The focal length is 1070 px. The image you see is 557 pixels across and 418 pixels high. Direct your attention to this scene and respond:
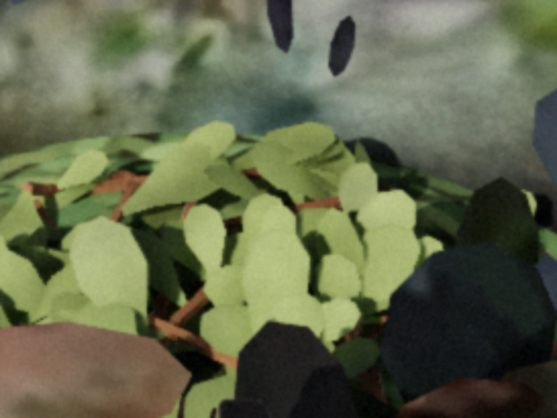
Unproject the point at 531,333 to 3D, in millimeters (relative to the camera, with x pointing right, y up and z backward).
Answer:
(32, -16, -139)

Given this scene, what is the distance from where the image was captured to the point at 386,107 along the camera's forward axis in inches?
10.09

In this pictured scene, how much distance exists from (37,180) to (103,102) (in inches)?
1.08

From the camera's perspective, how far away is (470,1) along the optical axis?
225mm

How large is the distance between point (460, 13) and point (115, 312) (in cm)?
9.8

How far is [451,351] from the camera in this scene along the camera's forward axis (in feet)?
0.44

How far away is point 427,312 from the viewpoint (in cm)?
13.3

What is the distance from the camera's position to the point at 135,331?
179mm

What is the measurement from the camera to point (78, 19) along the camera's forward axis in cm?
23.7

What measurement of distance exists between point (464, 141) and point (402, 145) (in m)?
0.02

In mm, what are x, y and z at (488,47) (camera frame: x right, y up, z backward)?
(43, 33, -232)

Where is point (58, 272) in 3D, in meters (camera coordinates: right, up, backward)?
(-0.040, -0.011, -0.191)

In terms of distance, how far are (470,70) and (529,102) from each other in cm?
1.4

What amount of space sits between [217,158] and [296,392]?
106 mm

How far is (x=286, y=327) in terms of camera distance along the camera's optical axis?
0.13m

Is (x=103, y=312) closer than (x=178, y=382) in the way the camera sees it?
No

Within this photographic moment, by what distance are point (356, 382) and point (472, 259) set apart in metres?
0.06

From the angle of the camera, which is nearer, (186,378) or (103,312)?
(186,378)

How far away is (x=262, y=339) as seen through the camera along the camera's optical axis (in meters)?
0.12

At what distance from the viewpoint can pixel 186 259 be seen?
202mm
